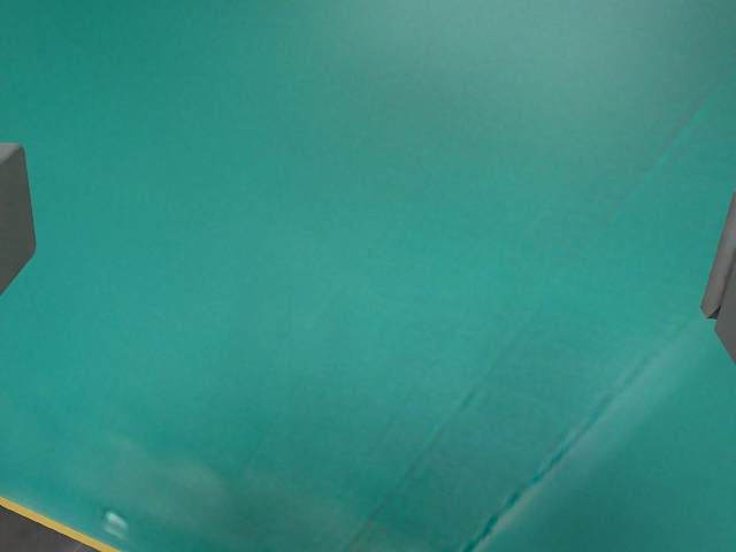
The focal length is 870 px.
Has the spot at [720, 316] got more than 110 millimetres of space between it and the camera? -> nope
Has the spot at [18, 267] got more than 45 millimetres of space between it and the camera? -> yep
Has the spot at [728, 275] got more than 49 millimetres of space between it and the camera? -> yep
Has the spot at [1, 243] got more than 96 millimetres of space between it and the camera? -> nope
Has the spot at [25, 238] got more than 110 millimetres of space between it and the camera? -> nope
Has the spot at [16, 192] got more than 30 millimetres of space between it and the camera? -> yep
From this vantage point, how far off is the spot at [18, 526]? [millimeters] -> 504 millimetres
